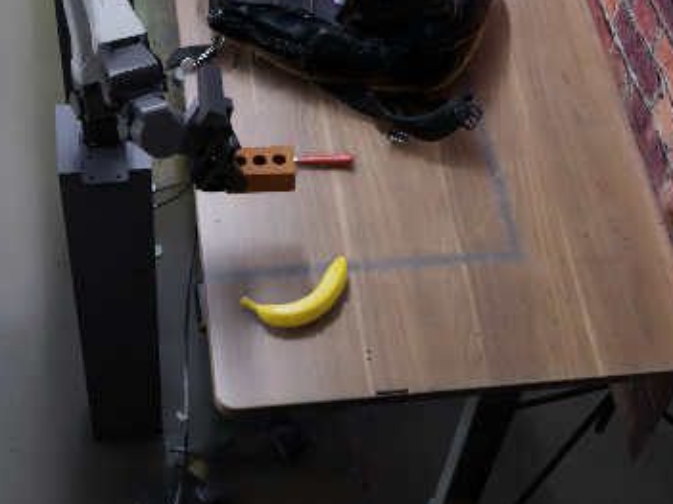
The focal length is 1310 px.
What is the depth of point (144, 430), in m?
2.698
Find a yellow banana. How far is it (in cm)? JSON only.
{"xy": [294, 313], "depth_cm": 187.1}
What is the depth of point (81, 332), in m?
2.363
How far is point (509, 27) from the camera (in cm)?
232.0
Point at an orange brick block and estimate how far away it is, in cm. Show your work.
Location: (269, 160)
Edge pixels: (261, 145), (261, 193)
Size in pixels = 193 - 145 = 48 px
Actual size ≈ 6.9 cm
Distance = focal length · actual size / size in pixels = 1310 · 6.9 / 48 = 188.3 cm
